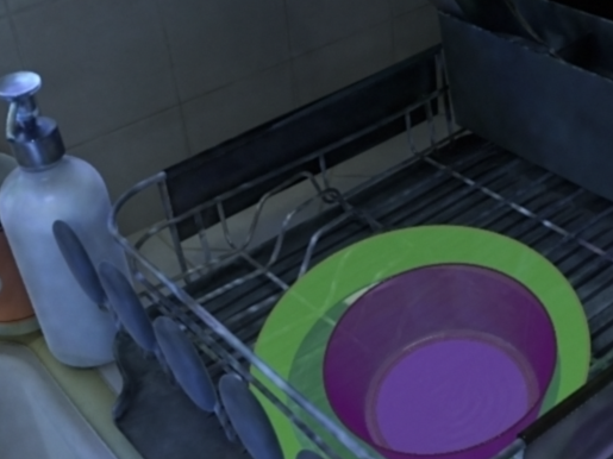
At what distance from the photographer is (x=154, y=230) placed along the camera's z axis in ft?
2.082

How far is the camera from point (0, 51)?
0.659m

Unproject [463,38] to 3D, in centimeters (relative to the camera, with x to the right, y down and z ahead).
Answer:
(11.6, -14.0, 70.1)

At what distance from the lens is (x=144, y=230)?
79.3 cm

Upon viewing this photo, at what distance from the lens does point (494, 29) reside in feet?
2.479

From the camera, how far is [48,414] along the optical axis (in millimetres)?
664

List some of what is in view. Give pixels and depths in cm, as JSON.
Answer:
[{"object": "purple bowl", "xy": [371, 357], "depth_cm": 52.1}]

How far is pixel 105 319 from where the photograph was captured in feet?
2.109

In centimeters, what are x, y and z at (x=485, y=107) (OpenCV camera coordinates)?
(13.7, -9.3, 72.3)

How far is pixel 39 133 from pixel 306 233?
8.63 inches

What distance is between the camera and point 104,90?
717mm

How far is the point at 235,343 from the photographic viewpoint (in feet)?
1.584
